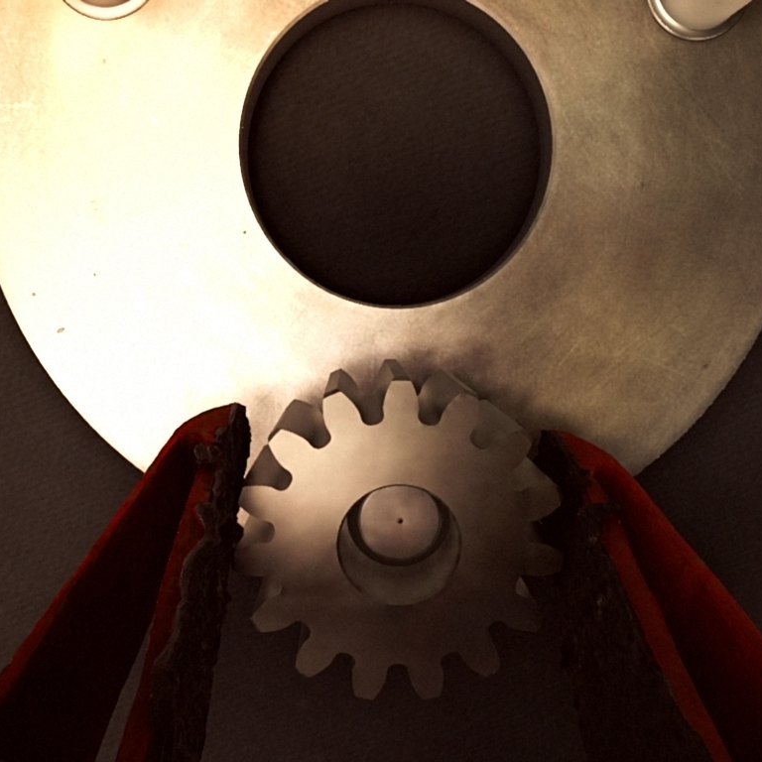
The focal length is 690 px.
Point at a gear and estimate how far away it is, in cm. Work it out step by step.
Pixel: (487, 482)
Edge pixels: (298, 672), (494, 406)
Apparent size = sqrt((494 - 298)^2 + (672 - 406)^2) = 330 px
Actual size ≈ 4.4 cm
Depth = focal length * actual size / apparent size = 690 * 4.4 / 330 = 9.2 cm
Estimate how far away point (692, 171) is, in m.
0.113
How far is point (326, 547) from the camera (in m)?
0.086
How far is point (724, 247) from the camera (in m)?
0.115
